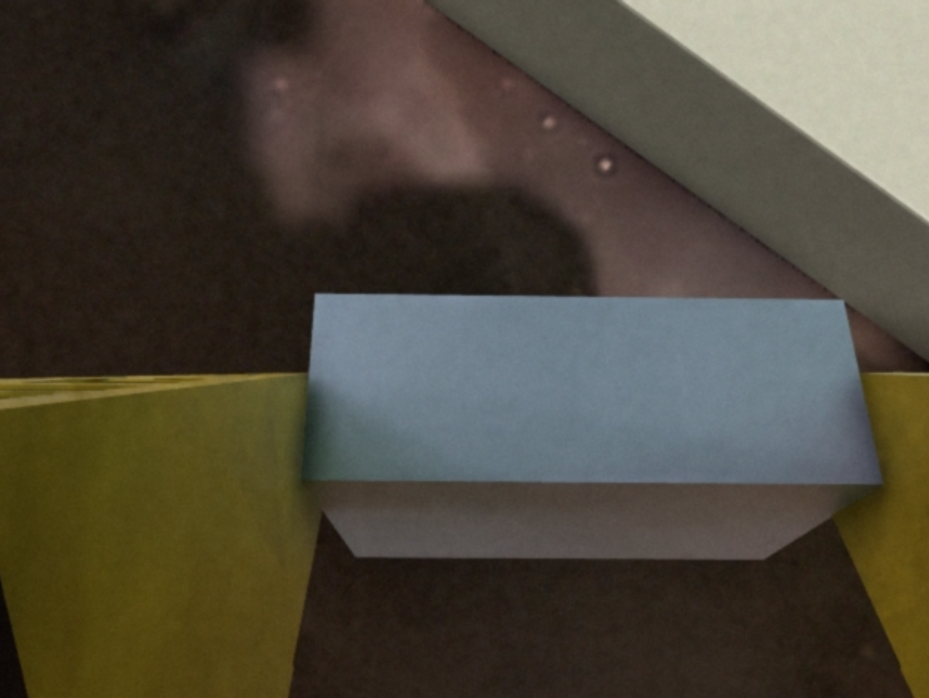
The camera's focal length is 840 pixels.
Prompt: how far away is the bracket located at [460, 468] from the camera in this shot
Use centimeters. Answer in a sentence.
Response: In this image, the depth of the bracket located at [460, 468] is roughly 8.0 cm.

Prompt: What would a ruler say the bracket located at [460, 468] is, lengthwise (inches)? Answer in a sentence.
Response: The actual length of the bracket located at [460, 468] is close to 2.2 in.

